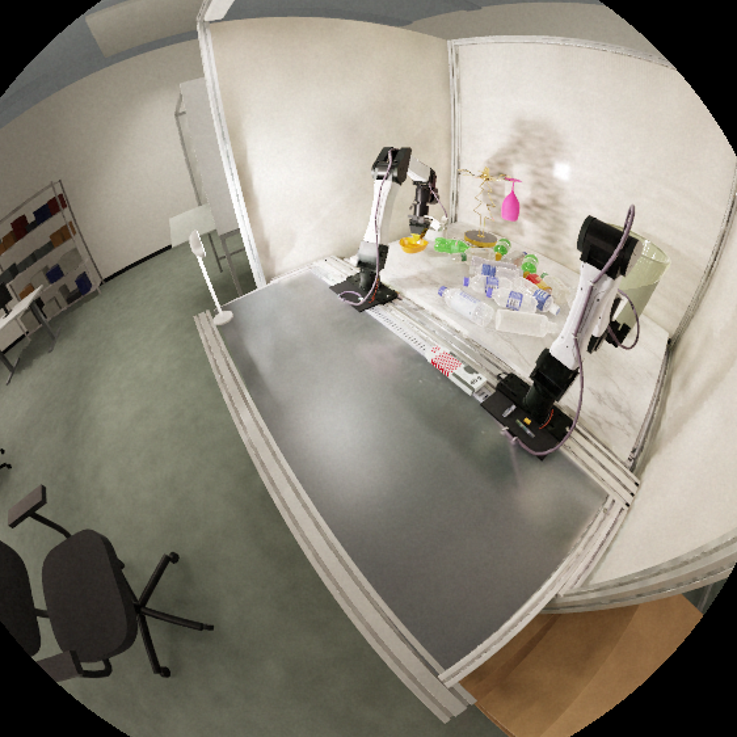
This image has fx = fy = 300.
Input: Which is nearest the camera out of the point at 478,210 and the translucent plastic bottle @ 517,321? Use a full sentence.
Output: For the point at 478,210 versus the translucent plastic bottle @ 517,321, closer to the camera is the translucent plastic bottle @ 517,321.
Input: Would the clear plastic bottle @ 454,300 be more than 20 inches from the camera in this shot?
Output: yes
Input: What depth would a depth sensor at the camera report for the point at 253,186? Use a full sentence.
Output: The camera sees the point at 253,186 at a depth of 31.1 inches.
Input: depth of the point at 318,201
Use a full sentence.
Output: The z-distance from the camera to the point at 318,201 is 37.8 inches.
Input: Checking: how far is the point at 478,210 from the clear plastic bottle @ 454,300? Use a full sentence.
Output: The straight-line distance between the point at 478,210 and the clear plastic bottle @ 454,300 is 31.8 inches.
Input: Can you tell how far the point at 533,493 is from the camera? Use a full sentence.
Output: Measured from the camera, the point at 533,493 is 18.3 inches away.
